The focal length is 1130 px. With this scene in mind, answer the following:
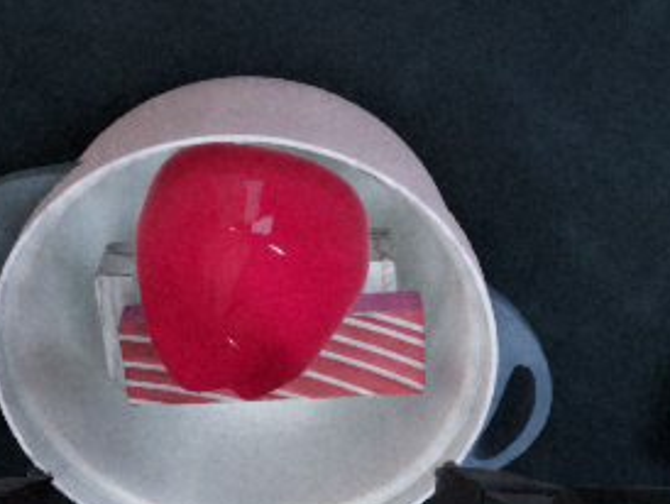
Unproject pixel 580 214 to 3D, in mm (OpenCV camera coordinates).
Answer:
(65, -10, 306)

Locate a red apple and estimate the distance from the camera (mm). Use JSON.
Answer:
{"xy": [209, 282], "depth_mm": 231}

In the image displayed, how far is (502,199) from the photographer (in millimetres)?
303

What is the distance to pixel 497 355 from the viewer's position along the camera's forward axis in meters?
0.26

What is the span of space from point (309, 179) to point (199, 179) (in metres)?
0.02

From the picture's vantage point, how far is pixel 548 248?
0.31 metres

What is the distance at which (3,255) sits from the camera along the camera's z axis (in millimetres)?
252

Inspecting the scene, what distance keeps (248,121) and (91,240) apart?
8.4cm

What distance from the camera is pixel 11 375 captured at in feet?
0.87

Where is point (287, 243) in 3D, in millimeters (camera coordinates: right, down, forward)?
(-10, -2, 230)

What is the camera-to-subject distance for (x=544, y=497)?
163 millimetres

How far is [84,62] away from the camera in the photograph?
280 millimetres

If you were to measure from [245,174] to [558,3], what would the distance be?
0.10 metres

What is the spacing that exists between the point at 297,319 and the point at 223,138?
0.04m

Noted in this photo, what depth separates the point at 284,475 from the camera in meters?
0.30
